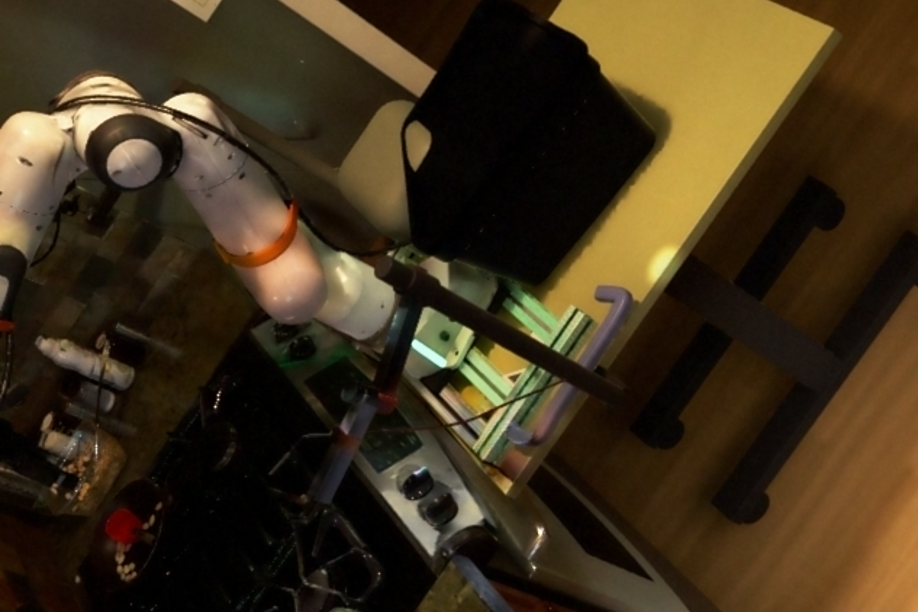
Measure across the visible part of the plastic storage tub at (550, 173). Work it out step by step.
True size ~ 34.3 cm
Edge pixels: (488, 272), (624, 97)
Apparent size = sqrt((624 - 488)**2 + (272 - 97)**2) = 222 px
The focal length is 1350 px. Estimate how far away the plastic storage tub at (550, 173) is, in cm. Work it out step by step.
Distance = focal length * true size / apparent size = 1350 * 34.3 / 222 = 208.6 cm
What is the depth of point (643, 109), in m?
2.195
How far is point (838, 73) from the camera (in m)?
3.063
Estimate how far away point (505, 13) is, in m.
2.110
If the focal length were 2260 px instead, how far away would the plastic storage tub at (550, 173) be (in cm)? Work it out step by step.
Distance = focal length * true size / apparent size = 2260 * 34.3 / 222 = 349.2 cm
